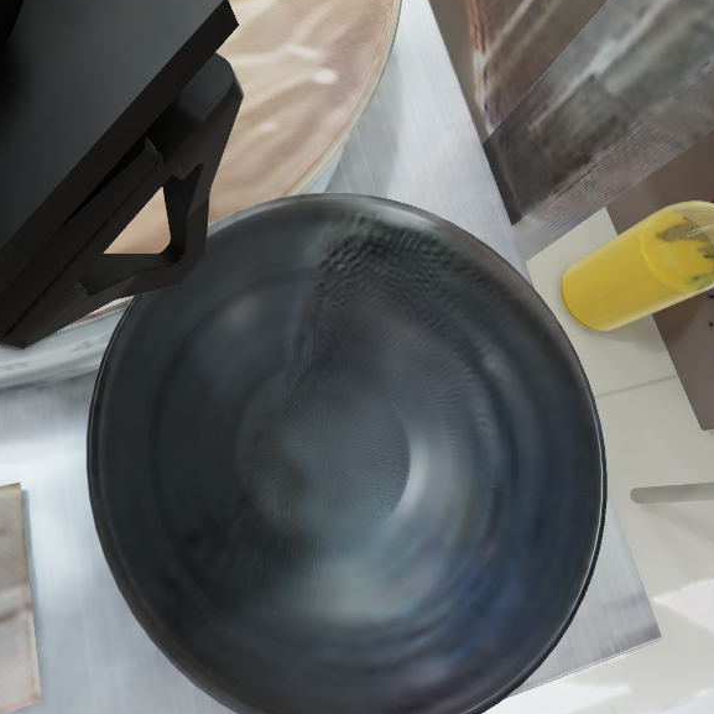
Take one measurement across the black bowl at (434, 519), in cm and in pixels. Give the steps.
Actual size ≈ 18.1 cm
Edge pixels: (158, 649), (538, 294)
Apparent size = √((538 - 158)² + (649 - 294)²) = 520 px
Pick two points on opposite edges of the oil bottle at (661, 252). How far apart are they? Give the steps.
Actual size ≈ 15.8 cm
Edge pixels: (645, 219), (685, 299)
Apparent size = √((685 - 645)² + (299 - 219)²) = 89 px
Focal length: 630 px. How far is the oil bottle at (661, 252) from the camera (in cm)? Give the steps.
Depth = focal length · actual size / apparent size = 630 · 15.8 / 89 = 111.8 cm
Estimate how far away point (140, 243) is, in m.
0.249
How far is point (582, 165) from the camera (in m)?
0.355
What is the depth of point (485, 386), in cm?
26.2
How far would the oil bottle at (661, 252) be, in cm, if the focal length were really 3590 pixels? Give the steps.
Depth = focal length · actual size / apparent size = 3590 · 15.8 / 89 = 637.3 cm
